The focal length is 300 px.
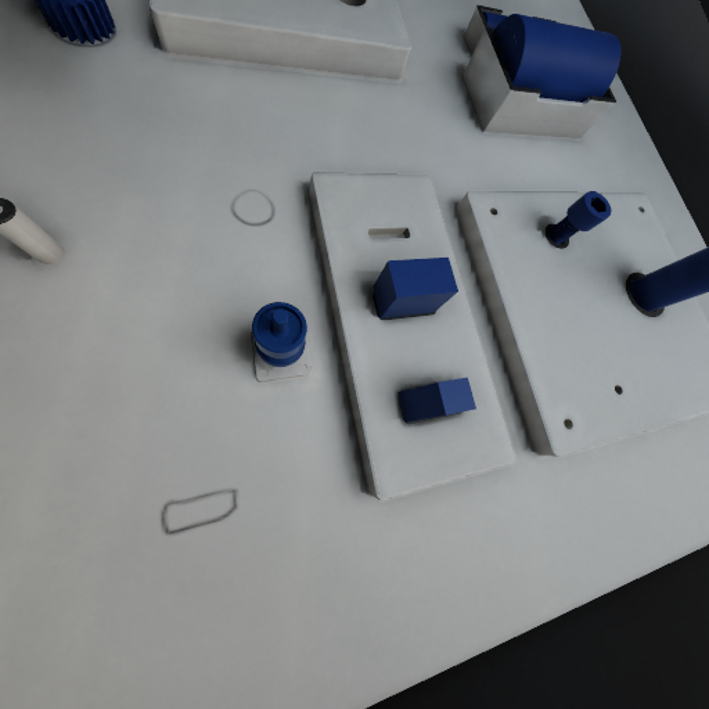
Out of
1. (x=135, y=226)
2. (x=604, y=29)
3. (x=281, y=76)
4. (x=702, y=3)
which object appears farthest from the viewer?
(x=702, y=3)

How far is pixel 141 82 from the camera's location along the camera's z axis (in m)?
0.12

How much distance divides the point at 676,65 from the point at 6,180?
1.408 feet

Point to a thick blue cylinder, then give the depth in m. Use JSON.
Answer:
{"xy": [565, 58], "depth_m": 0.135}

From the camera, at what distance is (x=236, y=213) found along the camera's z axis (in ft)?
0.36

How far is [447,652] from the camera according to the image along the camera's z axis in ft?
0.29

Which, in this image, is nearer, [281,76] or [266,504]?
[266,504]

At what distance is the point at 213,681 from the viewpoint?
75 millimetres

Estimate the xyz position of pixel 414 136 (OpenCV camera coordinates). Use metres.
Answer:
(0.028, -0.103, 0.142)

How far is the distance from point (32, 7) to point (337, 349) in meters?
0.17

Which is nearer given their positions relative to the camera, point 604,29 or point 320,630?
point 320,630

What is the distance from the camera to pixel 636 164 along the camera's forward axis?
0.18m

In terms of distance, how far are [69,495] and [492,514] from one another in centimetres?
12.5

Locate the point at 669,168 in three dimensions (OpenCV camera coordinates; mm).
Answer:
(206, -122, 196)

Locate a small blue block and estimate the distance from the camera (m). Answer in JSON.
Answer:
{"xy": [445, 398], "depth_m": 0.082}

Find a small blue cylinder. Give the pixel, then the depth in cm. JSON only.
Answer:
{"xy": [280, 321], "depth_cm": 6.8}

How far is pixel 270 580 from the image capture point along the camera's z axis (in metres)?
0.08

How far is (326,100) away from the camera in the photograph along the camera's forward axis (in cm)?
13.5

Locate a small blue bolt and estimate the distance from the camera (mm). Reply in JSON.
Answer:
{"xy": [589, 205], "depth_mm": 114}

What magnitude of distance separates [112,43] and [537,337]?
7.93 inches

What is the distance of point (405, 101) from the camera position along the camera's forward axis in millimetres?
146
